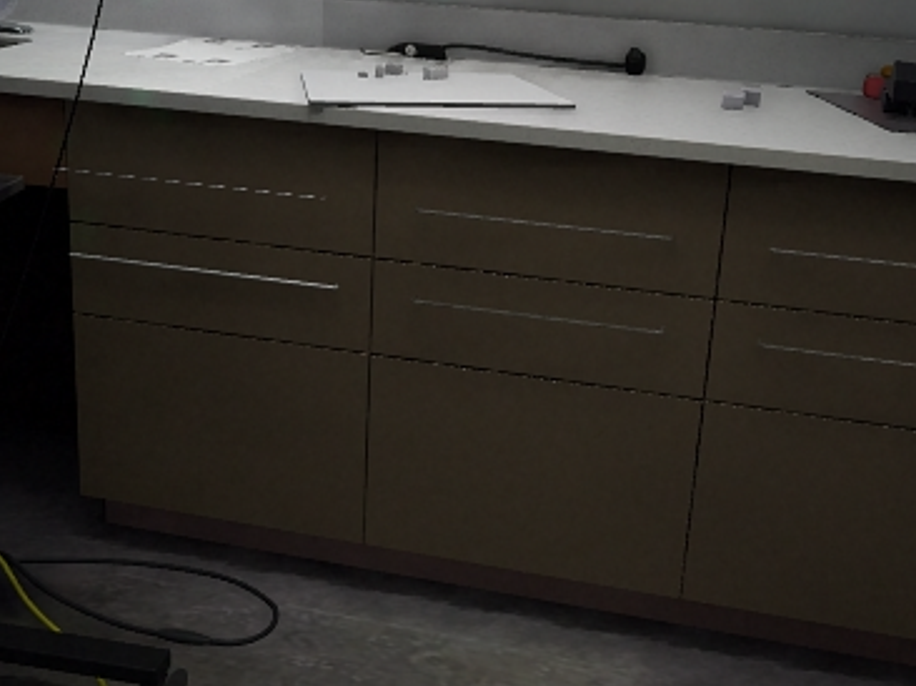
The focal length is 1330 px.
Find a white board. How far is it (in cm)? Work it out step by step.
Location: (374, 88)
Edges: (305, 88), (547, 92)
Apparent size = sqrt((547 - 305)**2 + (92 - 88)**2) = 242 px
Physical size ~ 41.1 cm
Distance = focal length * physical size / apparent size = 1330 * 41.1 / 242 = 225.9 cm
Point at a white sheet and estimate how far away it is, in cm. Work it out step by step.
Location: (241, 51)
Edges: (133, 51), (294, 51)
Apparent size = 294 - 133 = 161 px
Physical size ~ 31.0 cm
Distance = focal length * physical size / apparent size = 1330 * 31.0 / 161 = 256.1 cm
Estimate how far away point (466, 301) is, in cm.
214.0
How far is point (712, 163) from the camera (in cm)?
197.7
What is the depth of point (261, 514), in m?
2.36
